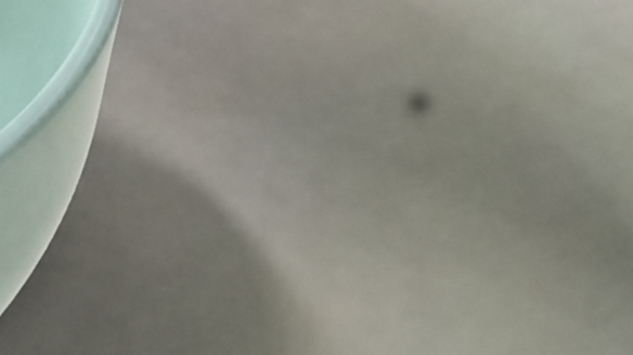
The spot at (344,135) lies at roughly 10 inches from the camera.
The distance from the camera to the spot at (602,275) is 9 inches.
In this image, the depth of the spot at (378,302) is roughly 9 inches.
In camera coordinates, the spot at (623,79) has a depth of 11 inches.
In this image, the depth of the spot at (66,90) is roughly 7 inches.
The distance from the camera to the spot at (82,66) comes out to 7 inches.
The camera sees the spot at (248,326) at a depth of 9 inches.
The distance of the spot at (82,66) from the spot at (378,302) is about 3 inches.
